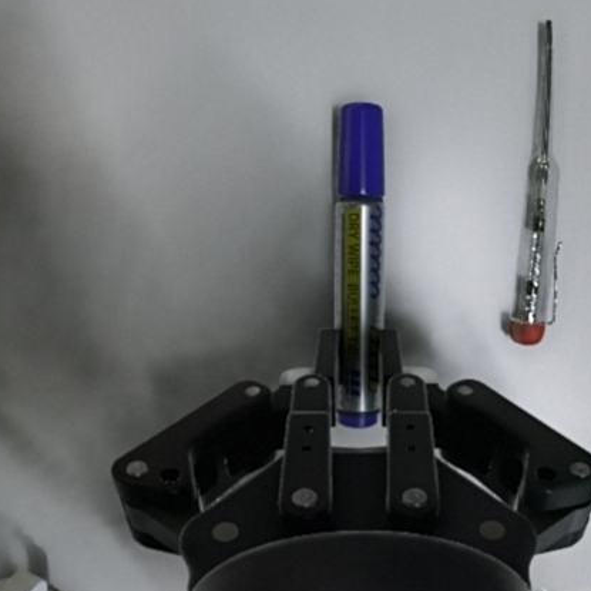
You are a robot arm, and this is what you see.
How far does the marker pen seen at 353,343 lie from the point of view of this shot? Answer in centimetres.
20.8 cm
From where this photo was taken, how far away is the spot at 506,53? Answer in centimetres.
20.5 cm
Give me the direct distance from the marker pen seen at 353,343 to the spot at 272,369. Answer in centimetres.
4.3 cm
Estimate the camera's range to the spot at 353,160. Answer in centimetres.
20.0 cm
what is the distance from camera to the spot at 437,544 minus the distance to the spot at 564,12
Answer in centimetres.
-11.6 cm
